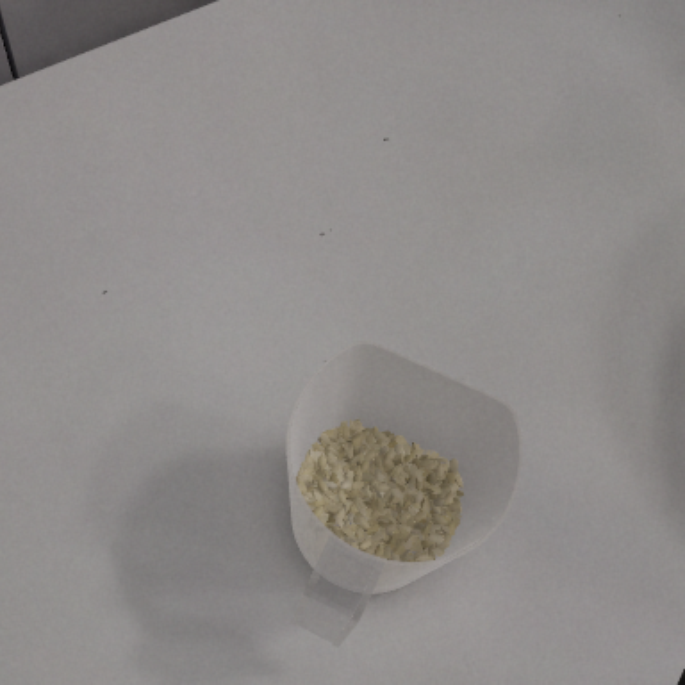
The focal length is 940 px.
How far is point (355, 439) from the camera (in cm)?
32.7
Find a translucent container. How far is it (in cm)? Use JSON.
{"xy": [359, 495], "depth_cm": 32.1}
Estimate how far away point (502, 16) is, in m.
0.45
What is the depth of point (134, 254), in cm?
39.4
